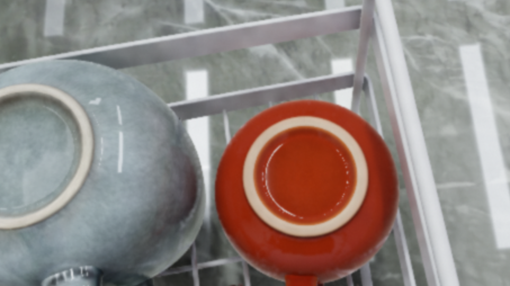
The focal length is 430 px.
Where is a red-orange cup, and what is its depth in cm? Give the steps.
Pixel: (294, 215)
Endpoints: (259, 113), (355, 270)
Size in pixels = √((355 − 259)² + (270 − 113)²) = 184 px
Real size ≈ 7.8 cm
Distance = focal length × real size ÷ size in pixels = 430 × 7.8 ÷ 184 = 18.2 cm
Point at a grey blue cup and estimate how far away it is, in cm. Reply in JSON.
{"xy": [35, 137], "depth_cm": 15.0}
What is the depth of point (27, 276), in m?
0.146
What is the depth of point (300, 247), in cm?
16.7
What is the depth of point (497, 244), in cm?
26.6
